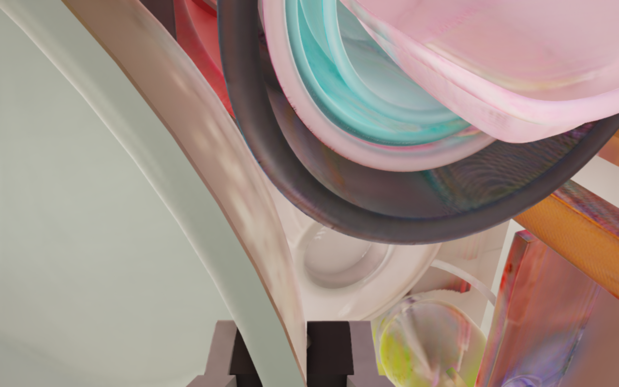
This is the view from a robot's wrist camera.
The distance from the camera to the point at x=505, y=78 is 45.0 cm.
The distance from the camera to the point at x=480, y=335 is 122.9 cm.
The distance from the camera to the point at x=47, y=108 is 14.6 cm.
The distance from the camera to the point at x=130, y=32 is 7.9 cm.
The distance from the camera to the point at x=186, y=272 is 16.0 cm.
